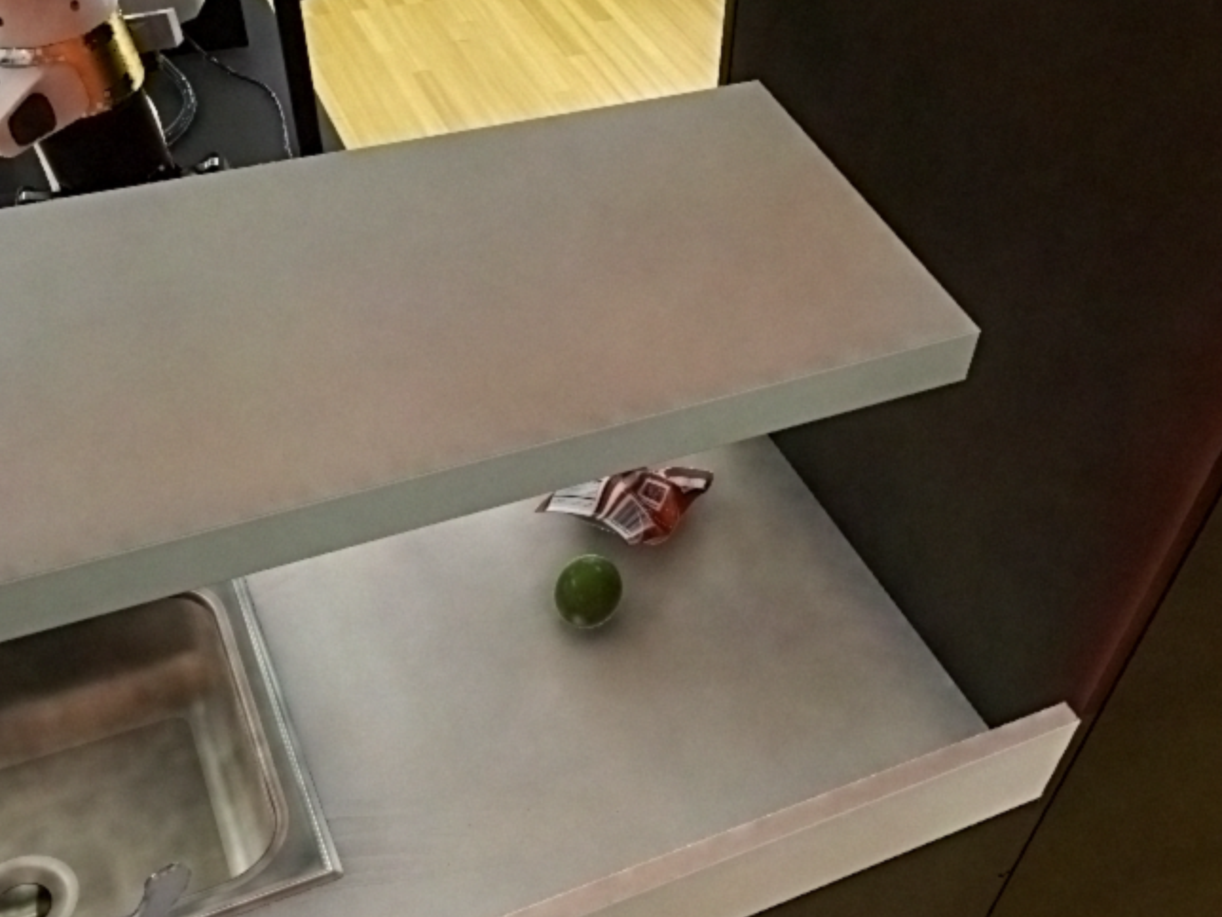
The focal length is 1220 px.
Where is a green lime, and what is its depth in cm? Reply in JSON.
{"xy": [589, 595], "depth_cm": 101.4}
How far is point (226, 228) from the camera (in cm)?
51.7
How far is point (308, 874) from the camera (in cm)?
88.5
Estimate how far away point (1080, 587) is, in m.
0.848
